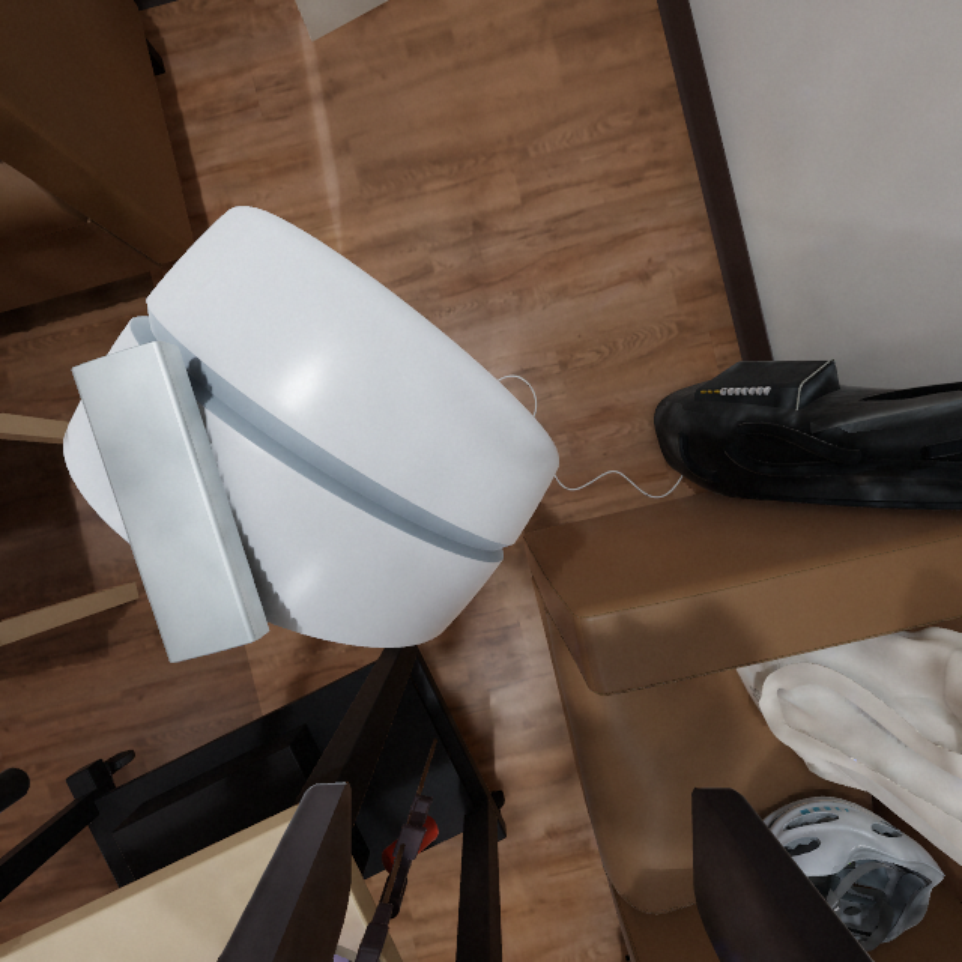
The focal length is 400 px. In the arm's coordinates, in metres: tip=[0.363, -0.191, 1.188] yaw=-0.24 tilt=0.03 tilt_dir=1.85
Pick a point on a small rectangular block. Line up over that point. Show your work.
Small rectangular block: at (208, 618)
Spot straight below the gripper: (488, 495)
Gap right in the image: about -0.087 m
Gap up in the image: about 0.017 m, ignoring height (the point only appears below the landing spot because of the viewpoint)
Image right, in the arm's axes = (cos(yaw), sin(yaw)) = (cos(-0.24), sin(-0.24)) = (0.971, -0.238)
Image up, in the arm's axes = (-sin(yaw), cos(yaw)) = (0.238, 0.971)
Move = gap right * image right + gap up * image up = -0.087 * (0.971, -0.238) + 0.017 * (0.238, 0.971) = (-0.080, 0.037) m
New position = tip + move = (0.363, -0.191) + (-0.080, 0.037) = (0.283, -0.154) m
Length of the move = sqrt((-0.080)^2 + 0.037^2) = 0.088 m
Lined up before moving (within 0.02 m)? 0.088 >= 0.02, so no
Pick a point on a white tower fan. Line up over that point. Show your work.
White tower fan: at (311, 364)
Spot straight below the gripper: (488, 495)
Gap right in the image: about -0.058 m
Gap up in the image: about 0.092 m
Image right, in the arm's axes = (cos(yaw), sin(yaw)) = (cos(-0.24), sin(-0.24)) = (0.971, -0.238)
Image up, in the arm's axes = (-sin(yaw), cos(yaw)) = (0.238, 0.971)
Move = gap right * image right + gap up * image up = -0.058 * (0.971, -0.238) + 0.092 * (0.238, 0.971) = (-0.034, 0.103) m
New position = tip + move = (0.363, -0.191) + (-0.034, 0.103) = (0.329, -0.088) m
Length of the move = sqrt((-0.034)^2 + 0.103^2) = 0.108 m
Lined up before moving (within 0.02 m)? 0.108 >= 0.02, so no
